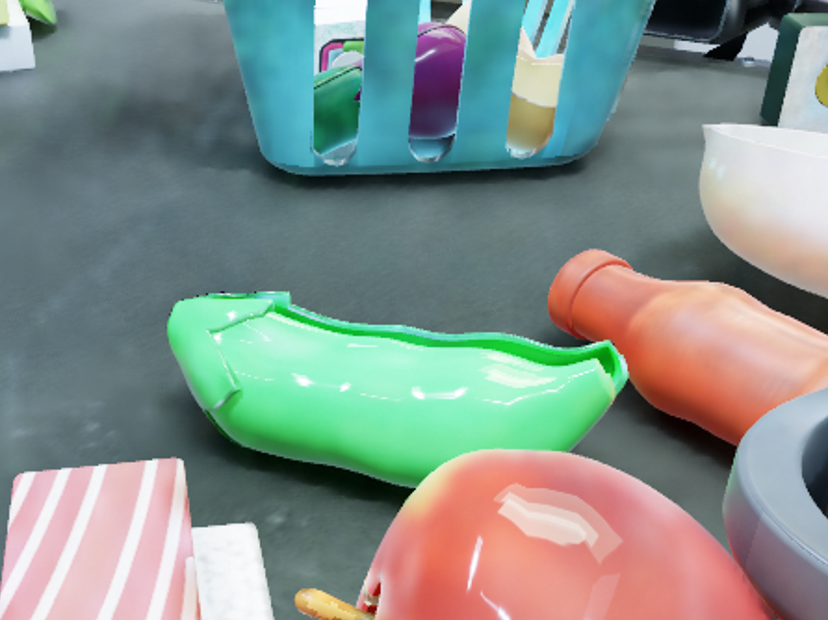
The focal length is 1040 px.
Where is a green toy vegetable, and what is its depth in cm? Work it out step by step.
Pixel: (310, 374)
Edge pixels: (178, 364), (584, 438)
Span in pixels = sqrt((584 - 178)^2 + (438 - 364)^2) = 413 px
Real span: about 7.8 cm
Distance from the camera = focal length * real span / span in pixels = 1040 * 7.8 / 413 = 19.6 cm
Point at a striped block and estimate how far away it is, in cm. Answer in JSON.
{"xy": [110, 587], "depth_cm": 13.3}
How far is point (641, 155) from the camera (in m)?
0.36
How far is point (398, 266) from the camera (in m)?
0.29
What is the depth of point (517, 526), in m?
0.11
